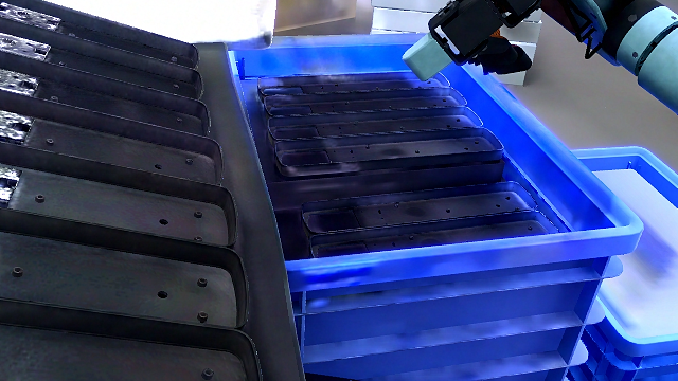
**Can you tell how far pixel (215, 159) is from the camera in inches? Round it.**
21 inches

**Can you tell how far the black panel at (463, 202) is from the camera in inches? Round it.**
37 inches

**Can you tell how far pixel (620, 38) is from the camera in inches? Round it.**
15 inches

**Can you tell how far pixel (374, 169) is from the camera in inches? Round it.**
36 inches

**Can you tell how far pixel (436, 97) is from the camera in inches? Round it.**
44 inches

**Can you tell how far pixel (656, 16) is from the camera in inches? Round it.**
15 inches

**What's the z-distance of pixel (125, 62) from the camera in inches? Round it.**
25 inches

